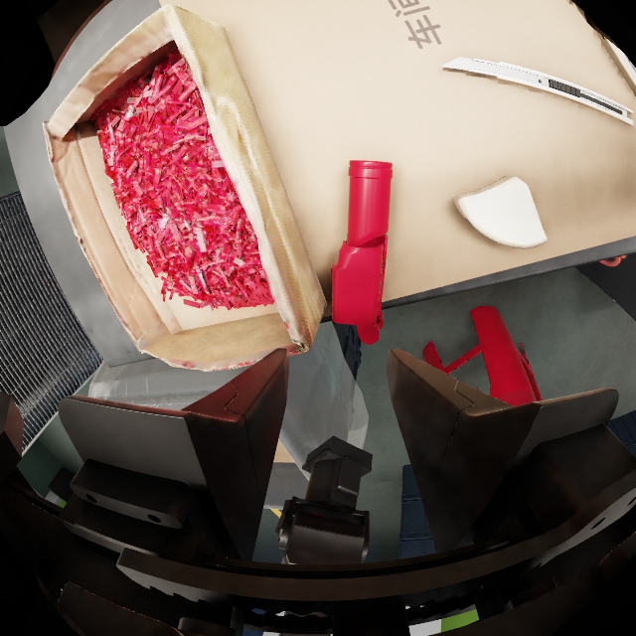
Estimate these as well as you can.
the white fan shaped block at (519, 224)/the red plastic stool at (505, 365) closer to camera - The white fan shaped block
closer to camera (the open rectangular tray at (154, 327) vs point (340, 204)) - Point (340, 204)
point (17, 310) vs point (549, 528) nearer - Point (549, 528)
point (410, 15) z distance from camera - 10.9 cm
